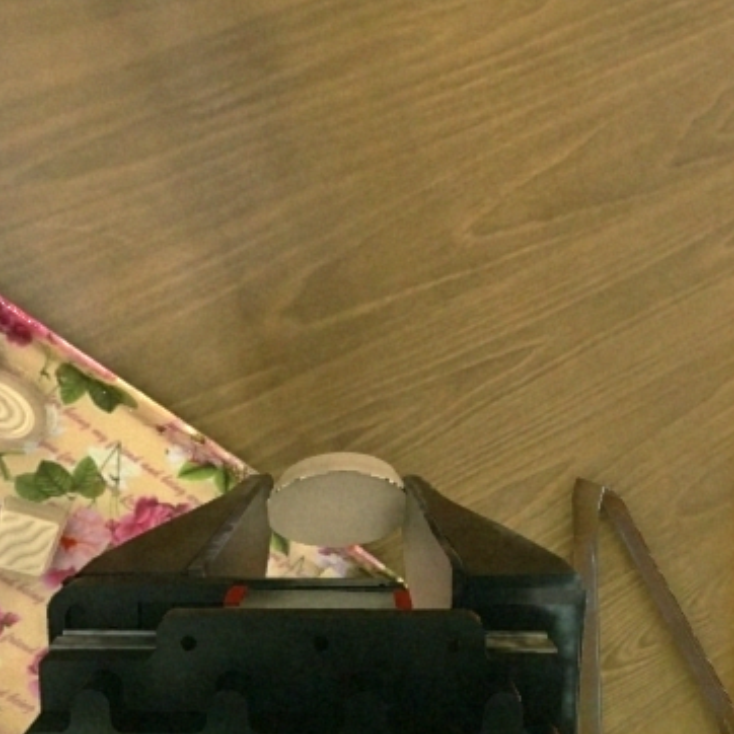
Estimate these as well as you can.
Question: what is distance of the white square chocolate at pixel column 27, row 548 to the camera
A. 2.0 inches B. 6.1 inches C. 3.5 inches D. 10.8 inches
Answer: D

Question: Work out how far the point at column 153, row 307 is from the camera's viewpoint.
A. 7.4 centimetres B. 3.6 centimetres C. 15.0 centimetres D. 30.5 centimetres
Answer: D

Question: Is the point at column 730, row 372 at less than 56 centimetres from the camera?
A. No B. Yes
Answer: B

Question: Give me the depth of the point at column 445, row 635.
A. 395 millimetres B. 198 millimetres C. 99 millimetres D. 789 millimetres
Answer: C

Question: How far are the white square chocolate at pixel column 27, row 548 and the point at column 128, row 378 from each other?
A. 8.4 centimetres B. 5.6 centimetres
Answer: A

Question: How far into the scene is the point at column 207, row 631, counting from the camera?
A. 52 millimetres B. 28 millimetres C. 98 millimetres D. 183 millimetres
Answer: C

